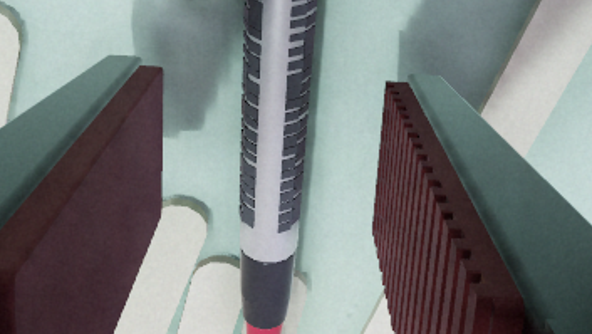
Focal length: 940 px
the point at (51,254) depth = 6.8 centimeters
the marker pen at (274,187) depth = 13.6 centimeters
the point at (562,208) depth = 7.5 centimeters
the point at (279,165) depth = 13.4 centimeters
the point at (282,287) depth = 15.0 centimeters
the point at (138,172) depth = 10.7 centimeters
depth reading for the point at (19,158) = 7.9 centimeters
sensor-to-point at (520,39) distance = 13.0 centimeters
